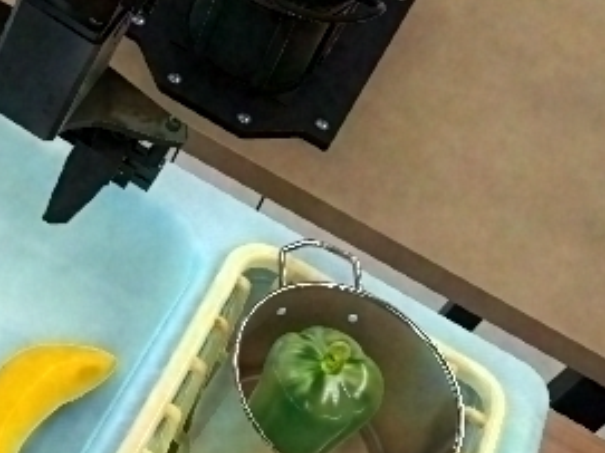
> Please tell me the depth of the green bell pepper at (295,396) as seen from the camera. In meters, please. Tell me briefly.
Looks like 0.421 meters.
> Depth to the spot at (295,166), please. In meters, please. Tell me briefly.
Depth: 0.678 meters.
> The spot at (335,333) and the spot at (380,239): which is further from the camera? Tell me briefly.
The spot at (380,239) is farther.
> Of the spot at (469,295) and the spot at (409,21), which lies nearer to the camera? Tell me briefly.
Looks like the spot at (469,295).
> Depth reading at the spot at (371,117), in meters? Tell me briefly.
Somewhere near 0.736 meters.
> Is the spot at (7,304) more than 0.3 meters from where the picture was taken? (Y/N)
Y
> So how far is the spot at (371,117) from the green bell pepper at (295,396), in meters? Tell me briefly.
Approximately 0.347 meters.
